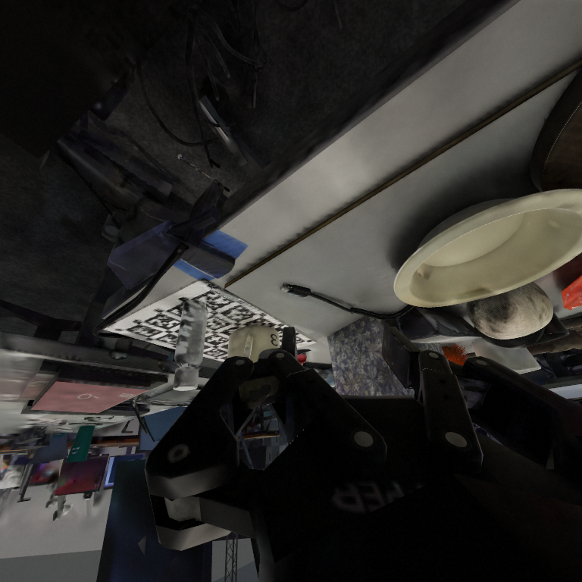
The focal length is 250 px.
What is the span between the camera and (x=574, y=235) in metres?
0.200

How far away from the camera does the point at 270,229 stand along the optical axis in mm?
222

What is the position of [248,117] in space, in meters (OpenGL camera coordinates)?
(-0.139, 0.562, -0.799)

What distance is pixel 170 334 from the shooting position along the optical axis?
15.39 inches

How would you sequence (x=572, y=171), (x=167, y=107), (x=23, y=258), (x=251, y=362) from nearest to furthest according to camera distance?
(x=251, y=362), (x=572, y=171), (x=167, y=107), (x=23, y=258)

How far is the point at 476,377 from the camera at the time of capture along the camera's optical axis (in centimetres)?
10.9

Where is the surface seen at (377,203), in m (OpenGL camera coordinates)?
(0.069, 0.070, -0.196)

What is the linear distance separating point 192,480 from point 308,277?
0.748 ft

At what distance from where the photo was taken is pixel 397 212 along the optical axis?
0.677 ft

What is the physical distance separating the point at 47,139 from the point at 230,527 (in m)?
0.628

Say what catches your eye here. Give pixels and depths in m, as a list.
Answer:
- black cable (296,289): 0.285 m
- small bottle (189,323): 0.294 m
- cream dish (467,258): 0.269 m

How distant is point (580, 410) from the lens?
0.081m

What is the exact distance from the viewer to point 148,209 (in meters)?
0.851

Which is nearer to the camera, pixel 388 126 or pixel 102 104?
pixel 388 126

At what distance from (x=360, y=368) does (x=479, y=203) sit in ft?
0.828

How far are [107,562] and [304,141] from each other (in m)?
1.112

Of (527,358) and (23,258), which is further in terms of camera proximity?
(23,258)

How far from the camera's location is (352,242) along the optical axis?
233 millimetres
